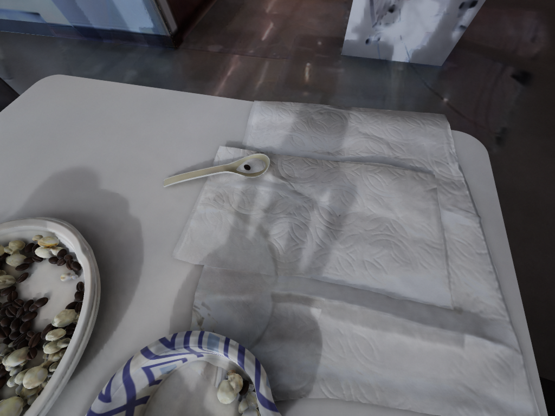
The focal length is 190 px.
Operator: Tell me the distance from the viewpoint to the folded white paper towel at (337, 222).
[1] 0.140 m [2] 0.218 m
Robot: 2
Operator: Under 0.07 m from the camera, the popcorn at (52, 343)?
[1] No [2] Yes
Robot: 1
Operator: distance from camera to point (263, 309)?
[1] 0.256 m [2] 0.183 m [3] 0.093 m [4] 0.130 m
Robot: 2
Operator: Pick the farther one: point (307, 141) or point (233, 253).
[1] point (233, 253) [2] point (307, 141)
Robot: 2
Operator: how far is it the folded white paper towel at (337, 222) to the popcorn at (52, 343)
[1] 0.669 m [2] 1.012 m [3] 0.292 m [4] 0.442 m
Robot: 3
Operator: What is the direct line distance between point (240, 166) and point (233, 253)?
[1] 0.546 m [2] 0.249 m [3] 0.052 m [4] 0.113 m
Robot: 4
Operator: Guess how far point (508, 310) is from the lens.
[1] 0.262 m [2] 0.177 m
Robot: 2
